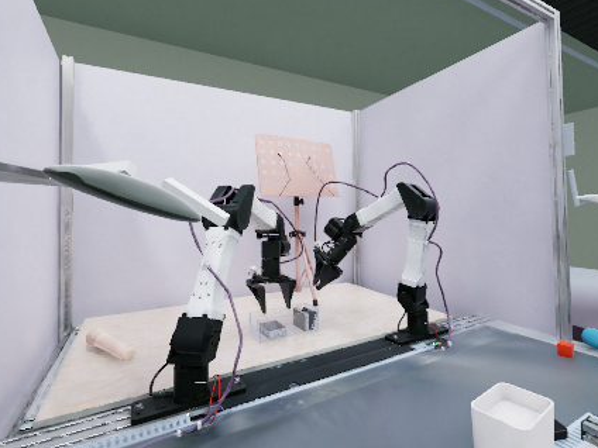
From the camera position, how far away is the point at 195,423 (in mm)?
643

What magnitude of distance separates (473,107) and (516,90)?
164 millimetres

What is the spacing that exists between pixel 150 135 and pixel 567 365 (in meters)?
1.547

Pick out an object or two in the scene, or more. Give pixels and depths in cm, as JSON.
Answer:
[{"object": "pink folding stand", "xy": [305, 181], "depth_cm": 145.6}, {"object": "clear plastic box", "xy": [271, 328], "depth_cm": 100.7}]

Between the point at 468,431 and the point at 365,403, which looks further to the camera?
the point at 365,403

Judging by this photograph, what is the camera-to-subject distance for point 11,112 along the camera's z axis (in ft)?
2.593

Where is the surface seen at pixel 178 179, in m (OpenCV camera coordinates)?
(-0.467, -0.198, 1.450)

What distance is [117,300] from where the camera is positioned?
139.2 centimetres

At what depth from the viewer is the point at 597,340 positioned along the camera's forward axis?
29.98 inches

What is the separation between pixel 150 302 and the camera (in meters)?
1.434

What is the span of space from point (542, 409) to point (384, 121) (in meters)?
1.335

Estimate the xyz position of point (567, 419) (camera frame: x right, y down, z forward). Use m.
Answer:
(0.472, 0.335, 0.536)

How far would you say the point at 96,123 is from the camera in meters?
1.337

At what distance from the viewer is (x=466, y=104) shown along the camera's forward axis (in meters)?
1.093

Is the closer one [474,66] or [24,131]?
[24,131]

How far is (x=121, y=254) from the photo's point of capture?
4.558 feet

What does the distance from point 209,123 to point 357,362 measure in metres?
1.150

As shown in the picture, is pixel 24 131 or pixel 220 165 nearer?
pixel 24 131
